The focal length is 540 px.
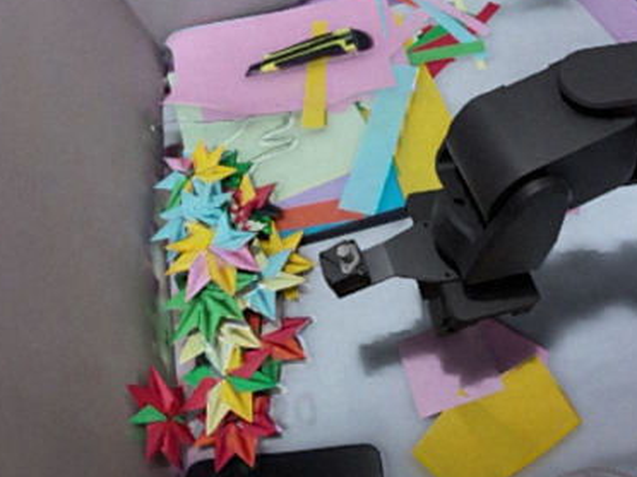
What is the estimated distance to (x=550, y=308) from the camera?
0.434 meters

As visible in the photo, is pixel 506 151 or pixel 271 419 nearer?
pixel 506 151

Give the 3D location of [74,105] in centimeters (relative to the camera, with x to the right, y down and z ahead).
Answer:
(-23.0, -13.2, 46.7)

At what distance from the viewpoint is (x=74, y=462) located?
1.036ft

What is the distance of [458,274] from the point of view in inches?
13.23

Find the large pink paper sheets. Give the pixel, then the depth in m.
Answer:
[201, 62], 0.721 m

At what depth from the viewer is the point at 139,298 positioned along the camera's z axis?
485 millimetres

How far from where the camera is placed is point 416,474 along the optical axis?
1.288 ft

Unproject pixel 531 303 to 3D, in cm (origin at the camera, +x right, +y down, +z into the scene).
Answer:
(13.9, 4.0, 33.1)

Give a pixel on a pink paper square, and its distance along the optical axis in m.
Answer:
[427, 365], 0.434 m

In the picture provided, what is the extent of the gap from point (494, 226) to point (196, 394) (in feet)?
0.991

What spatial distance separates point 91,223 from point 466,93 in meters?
0.419

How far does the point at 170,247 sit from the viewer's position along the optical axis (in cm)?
50.8

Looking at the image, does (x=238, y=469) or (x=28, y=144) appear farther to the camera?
(x=238, y=469)

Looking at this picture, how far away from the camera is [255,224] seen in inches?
20.78

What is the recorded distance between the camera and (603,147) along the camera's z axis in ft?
0.820

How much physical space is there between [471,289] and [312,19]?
20.10 inches

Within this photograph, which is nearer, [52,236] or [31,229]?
[31,229]

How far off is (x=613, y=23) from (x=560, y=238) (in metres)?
0.334
